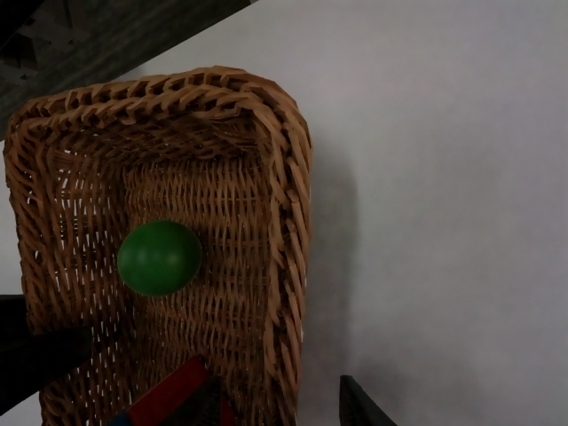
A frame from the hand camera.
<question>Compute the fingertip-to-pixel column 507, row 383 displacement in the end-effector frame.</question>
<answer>Right by 4.5 inches; up by 0.2 inches; forward by 0.2 inches.</answer>
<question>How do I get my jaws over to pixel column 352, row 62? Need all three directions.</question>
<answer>Right by 1.5 inches; up by 6.8 inches; forward by 0.4 inches.</answer>
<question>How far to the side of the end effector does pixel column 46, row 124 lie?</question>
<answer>Left by 4.9 inches.</answer>
